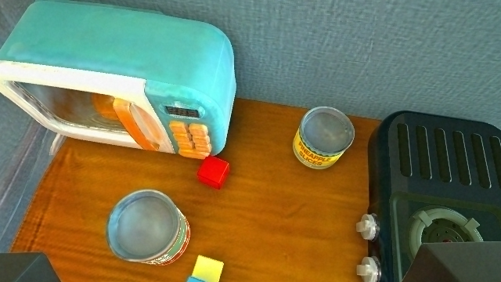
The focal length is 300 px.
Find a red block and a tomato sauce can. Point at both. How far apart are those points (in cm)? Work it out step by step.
Red block: pixel (215, 177), depth ≈ 35.9 cm
Tomato sauce can: pixel (164, 234), depth ≈ 29.0 cm
Offset in the image plane ≈ 6.2 cm
Depth offset = 35.9 − 29.0 = 6.9 cm
Total distance = √(offset in the image plane² + depth offset²) = √(6.2² + 6.9²) = 9.3 cm
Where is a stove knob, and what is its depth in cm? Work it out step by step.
Location: (368, 219)
Edge pixels: (365, 214), (365, 238)
Apparent size = 238 − 214 = 24 px
Physical size ≈ 2.8 cm
Distance = focal length × physical size ÷ apparent size = 300 × 2.8 ÷ 24 = 35.0 cm
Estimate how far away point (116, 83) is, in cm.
26.2
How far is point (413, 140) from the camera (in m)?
0.38
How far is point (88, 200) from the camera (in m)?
0.37
